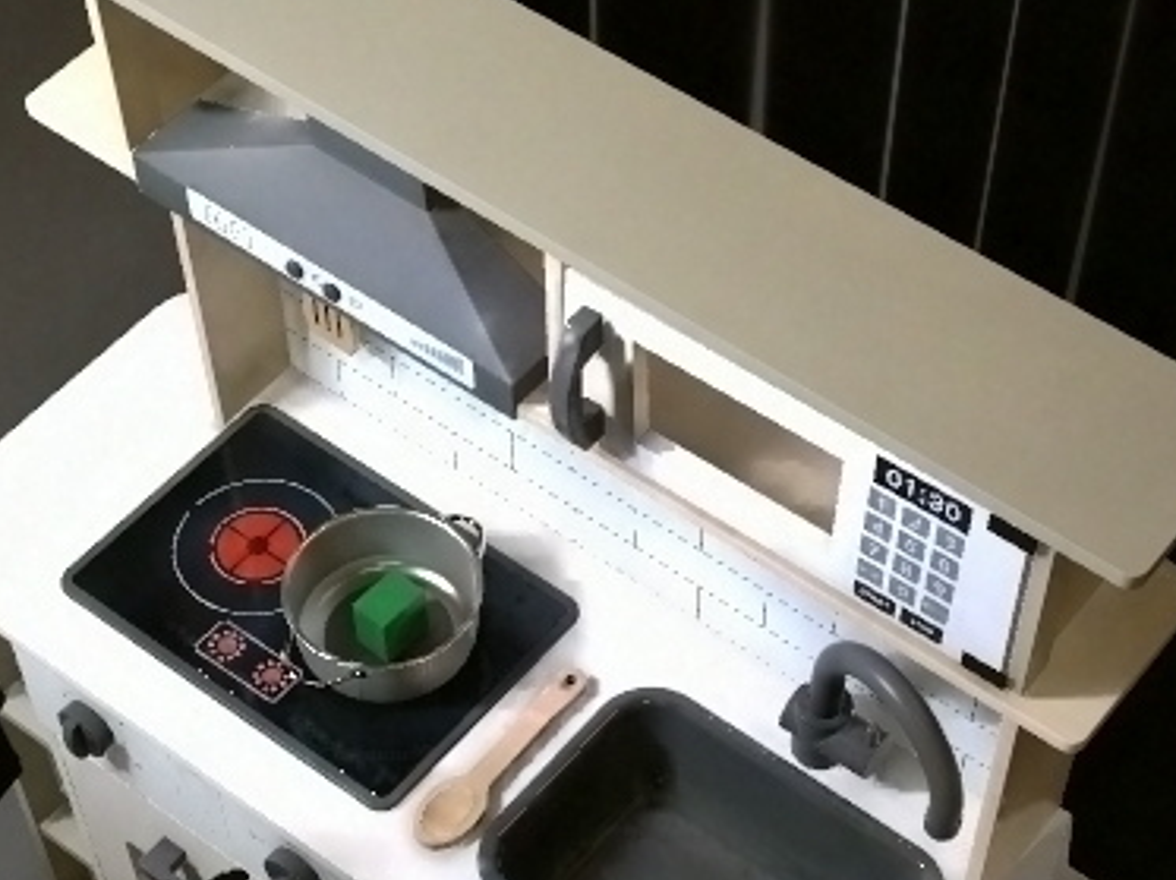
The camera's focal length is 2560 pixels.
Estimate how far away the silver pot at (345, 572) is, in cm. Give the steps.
Actual size: about 12.6 cm
Edges: (374, 702), (386, 505)
Apparent size = sqrt((386 - 374)^2 + (702 - 505)^2) = 197 px
Distance = focal length * actual size / apparent size = 2560 * 12.6 / 197 = 163.7 cm
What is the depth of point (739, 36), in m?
2.397
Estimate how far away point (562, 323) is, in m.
1.275
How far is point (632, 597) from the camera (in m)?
1.606
